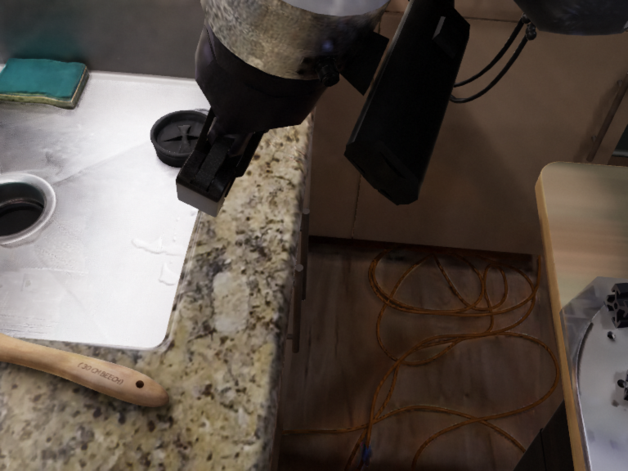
How far do you reckon the wooden spatula at (15, 352) is from the spot at pixel (582, 350) in m? 0.423
distance the spot at pixel (620, 125) and the spot at pixel (459, 109)
Give it in m. 0.297
How much distance separates the camera from the wooden spatula at (15, 352) in m? 0.520
Next, the distance between the spot at pixel (169, 328) and the spot at pixel (247, 153). Give it in m. 0.203
How far does the camera sit from the spot at pixel (459, 109) in m? 1.263
Tell me which of the spot at pixel (408, 81) and the spot at pixel (620, 125) is more distant from the lens. spot at pixel (620, 125)
Would the spot at pixel (288, 297) be farther from the viewpoint than the spot at pixel (582, 350)? (Y/N) Y
What's the depth to the spot at pixel (169, 328) in m? 0.562
